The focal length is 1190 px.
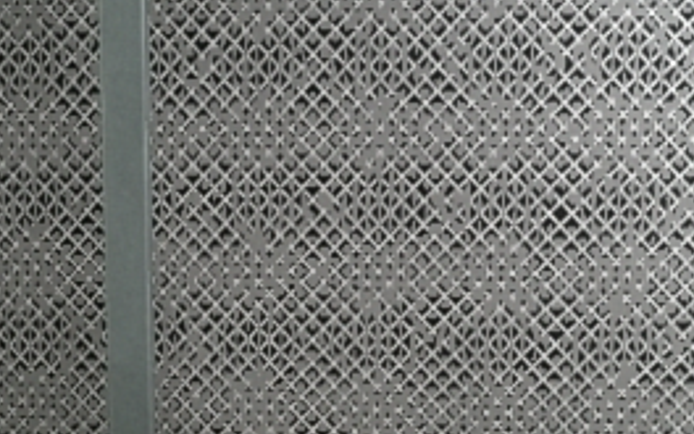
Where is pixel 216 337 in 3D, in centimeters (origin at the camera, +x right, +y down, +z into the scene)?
(-2.8, 2.6, 25.5)

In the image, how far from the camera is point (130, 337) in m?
0.128

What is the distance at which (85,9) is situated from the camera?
24.6 centimetres

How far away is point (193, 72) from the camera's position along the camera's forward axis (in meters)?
0.247

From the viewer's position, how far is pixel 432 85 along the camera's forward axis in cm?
24.7

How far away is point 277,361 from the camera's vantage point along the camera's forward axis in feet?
0.836

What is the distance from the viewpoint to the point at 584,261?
0.251 meters

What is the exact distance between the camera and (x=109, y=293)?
12.7cm

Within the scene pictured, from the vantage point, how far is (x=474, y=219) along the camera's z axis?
0.250 m

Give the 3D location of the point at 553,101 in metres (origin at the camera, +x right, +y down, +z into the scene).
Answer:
(0.041, -0.023, 0.247)

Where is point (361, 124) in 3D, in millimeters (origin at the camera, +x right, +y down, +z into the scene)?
(3, -19, 248)

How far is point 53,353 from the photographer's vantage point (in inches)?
10.08
